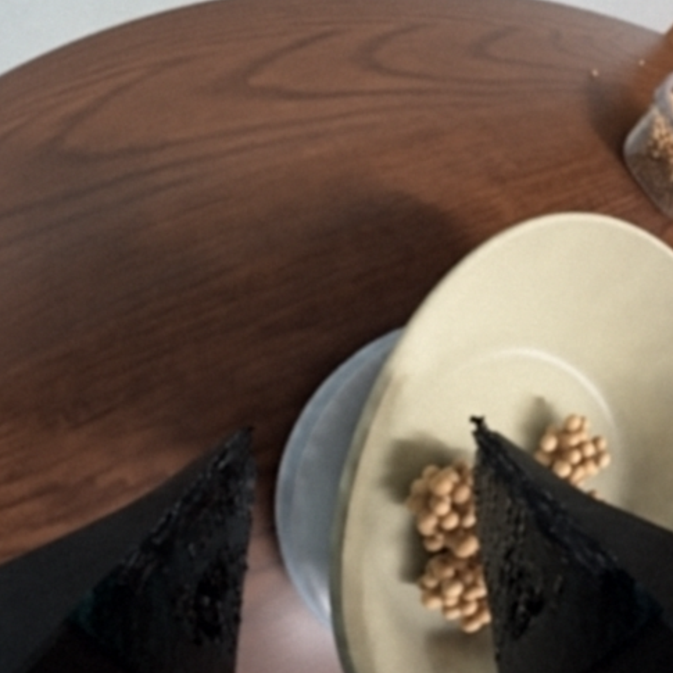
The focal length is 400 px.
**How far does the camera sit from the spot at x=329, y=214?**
Somewhere near 19.0 cm.

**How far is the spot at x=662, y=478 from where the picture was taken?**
Close to 12.7 cm.

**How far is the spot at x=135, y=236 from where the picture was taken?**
Roughly 16.9 cm.

